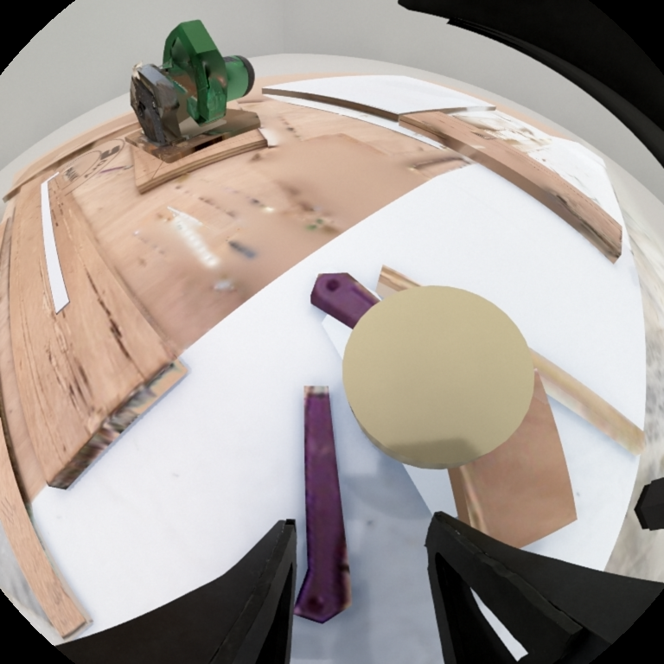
For this image, is the beige disc near (408, 364) less than 7 centimetres away from the camera?
Options: No | Yes
No

Check which of the surface at (572, 513) and the white panel near (408, 95) is farther from the camera.
Options: the white panel near (408, 95) | the surface at (572, 513)
the white panel near (408, 95)

How far is the beige disc near (408, 364) from the purple tapered bar near (322, 491)?
Options: 32.6 centimetres | 7.7 centimetres | 12.5 centimetres | 20.2 centimetres
7.7 centimetres

Which of the wooden plank near (81, 370) and the green electric saw near (170, 118) is at the front, depth-wise?
Options: the green electric saw | the wooden plank
the wooden plank

What's the camera-distance offset of the long wooden strip near (617, 423) beyond the surface at (412, 427)?
Options: 4.2 centimetres | 14.5 centimetres | 2.2 centimetres | 7.8 centimetres
2.2 centimetres

How far does the surface at (465, 405) lie from the point of view of this shot?
Options: 11.9 centimetres | 19.6 centimetres
11.9 centimetres

What is the distance between the camera and the purple tapered bar near (322, 491)?
Options: 13.0 centimetres | 19.9 centimetres
13.0 centimetres

